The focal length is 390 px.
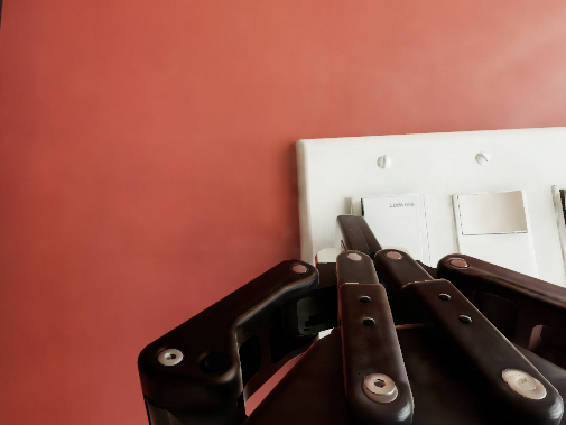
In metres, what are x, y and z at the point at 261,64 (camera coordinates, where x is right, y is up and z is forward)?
(-0.011, 0.076, 0.200)

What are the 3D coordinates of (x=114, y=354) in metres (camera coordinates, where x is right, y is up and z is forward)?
(-0.077, -0.065, 0.175)

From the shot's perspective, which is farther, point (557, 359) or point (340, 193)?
point (340, 193)

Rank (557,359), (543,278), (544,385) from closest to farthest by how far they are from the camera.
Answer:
(544,385), (557,359), (543,278)

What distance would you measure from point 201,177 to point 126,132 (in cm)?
4.6

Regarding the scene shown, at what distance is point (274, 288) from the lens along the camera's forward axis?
0.109 m

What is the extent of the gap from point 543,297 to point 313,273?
0.060m

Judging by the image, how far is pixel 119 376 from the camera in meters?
0.174

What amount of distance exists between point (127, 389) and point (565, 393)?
0.538ft

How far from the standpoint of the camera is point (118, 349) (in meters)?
0.176

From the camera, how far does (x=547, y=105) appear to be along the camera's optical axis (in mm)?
192

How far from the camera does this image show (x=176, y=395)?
0.081 metres

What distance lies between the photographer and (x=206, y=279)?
181 mm

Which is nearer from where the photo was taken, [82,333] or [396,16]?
[82,333]

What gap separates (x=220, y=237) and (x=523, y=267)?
13.7 centimetres

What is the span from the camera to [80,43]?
205 millimetres

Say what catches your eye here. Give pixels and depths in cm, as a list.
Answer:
- rocker switch (473,221): 17.6 cm

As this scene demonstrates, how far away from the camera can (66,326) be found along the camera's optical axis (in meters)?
0.178
